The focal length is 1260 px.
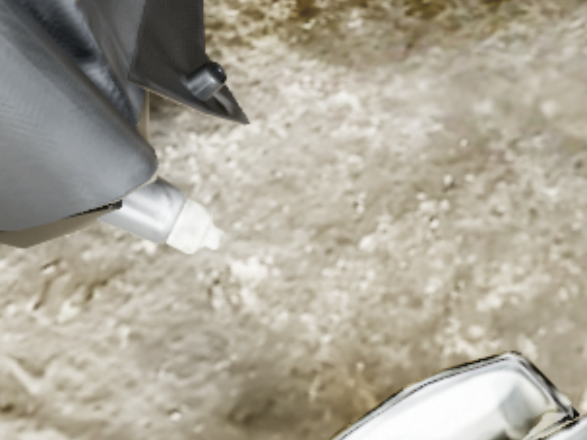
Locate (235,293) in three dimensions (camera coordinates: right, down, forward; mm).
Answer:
(-30, 38, 656)

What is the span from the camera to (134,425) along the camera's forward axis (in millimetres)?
629

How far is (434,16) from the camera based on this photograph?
0.720m

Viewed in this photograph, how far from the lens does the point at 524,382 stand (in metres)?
0.499

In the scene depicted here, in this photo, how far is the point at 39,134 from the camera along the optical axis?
1.777 ft

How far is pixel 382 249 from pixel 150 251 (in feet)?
0.405

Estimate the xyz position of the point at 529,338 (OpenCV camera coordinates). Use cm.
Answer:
(11.5, 5.8, 62.8)

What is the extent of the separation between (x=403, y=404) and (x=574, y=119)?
0.249 meters

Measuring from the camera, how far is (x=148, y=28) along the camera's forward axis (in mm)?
621

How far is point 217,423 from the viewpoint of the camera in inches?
24.59

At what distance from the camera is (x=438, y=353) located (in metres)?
0.629

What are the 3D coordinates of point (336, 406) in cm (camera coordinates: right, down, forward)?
(2.1, 9.2, 62.2)

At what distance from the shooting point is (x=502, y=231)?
2.150ft

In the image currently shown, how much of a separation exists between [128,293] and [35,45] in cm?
18.1

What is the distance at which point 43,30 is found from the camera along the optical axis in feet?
1.743
